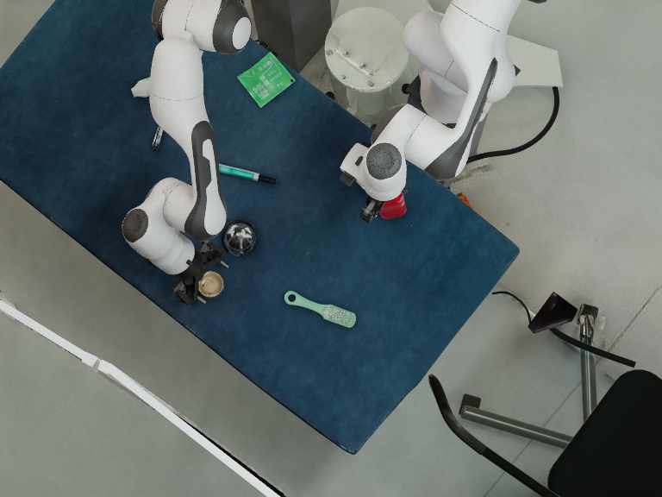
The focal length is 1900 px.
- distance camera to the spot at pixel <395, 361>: 13.9 feet
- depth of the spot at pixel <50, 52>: 14.3 feet
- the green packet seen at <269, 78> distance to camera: 14.2 feet
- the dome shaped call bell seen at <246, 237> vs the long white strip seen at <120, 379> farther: the dome shaped call bell
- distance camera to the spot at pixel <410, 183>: 14.1 feet
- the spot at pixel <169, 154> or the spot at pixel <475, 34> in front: the spot at pixel <475, 34>
